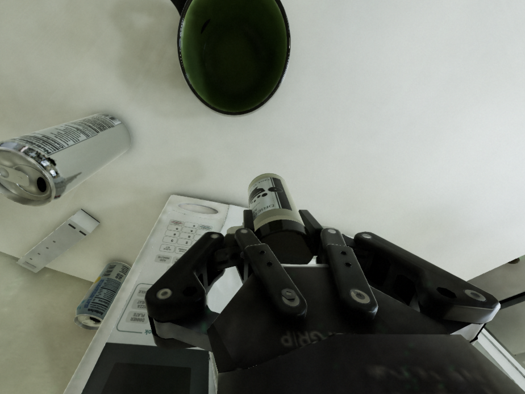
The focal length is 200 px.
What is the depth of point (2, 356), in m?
0.35
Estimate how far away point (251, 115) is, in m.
0.28
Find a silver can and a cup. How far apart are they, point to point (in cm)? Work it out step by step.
Silver can: pixel (69, 158), depth ≈ 18.4 cm
Cup: pixel (217, 16), depth ≈ 21.0 cm
Gap across the image ≈ 20.7 cm
Depth gap = 21.0 - 18.4 = 2.6 cm
Straight-line distance = sqrt(gap across the image^2 + depth gap^2) = sqrt(20.7^2 + 2.6^2) = 20.9 cm
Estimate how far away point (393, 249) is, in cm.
10.6
